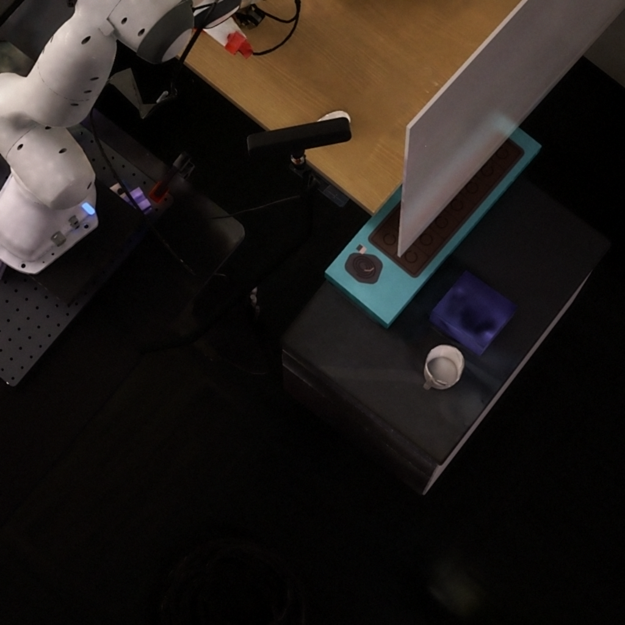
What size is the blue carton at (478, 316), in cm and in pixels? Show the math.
Real size ≈ 12.4 cm
Edge pixels: (445, 294), (499, 331)
Size in pixels = √((499 − 445)² + (331 − 294)²) = 65 px
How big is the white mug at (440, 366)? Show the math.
Real size ≈ 7.5 cm
Edge pixels: (424, 366), (463, 368)
Size in pixels = √((463 − 424)² + (368 − 366)²) = 39 px
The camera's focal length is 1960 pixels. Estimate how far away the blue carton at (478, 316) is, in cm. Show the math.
Distance from the camera = focal length × real size ÷ size in pixels = 1960 × 12.4 ÷ 65 = 373.9 cm
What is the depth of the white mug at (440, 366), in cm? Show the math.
Distance from the camera = focal length × real size ÷ size in pixels = 1960 × 7.5 ÷ 39 = 376.9 cm
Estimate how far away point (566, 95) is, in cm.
444.8
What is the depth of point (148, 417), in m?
4.28
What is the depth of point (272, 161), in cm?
440.5
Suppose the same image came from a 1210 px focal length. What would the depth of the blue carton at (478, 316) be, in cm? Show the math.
Distance from the camera = focal length × real size ÷ size in pixels = 1210 × 12.4 ÷ 65 = 230.8 cm
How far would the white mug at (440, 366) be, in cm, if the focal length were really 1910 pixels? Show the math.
Distance from the camera = focal length × real size ÷ size in pixels = 1910 × 7.5 ÷ 39 = 367.3 cm
